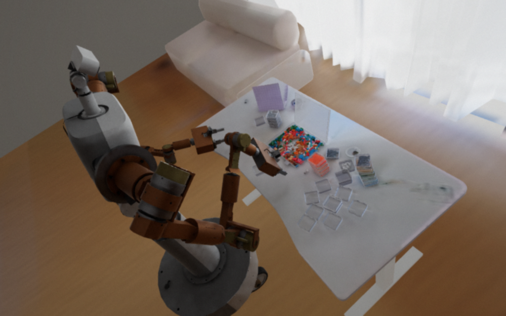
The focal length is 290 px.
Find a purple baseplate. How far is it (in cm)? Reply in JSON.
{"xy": [265, 100], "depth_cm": 158.2}
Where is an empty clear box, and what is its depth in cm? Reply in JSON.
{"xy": [306, 222], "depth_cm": 109.2}
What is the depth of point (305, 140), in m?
1.371
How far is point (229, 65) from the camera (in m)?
2.759
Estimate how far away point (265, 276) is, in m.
1.697
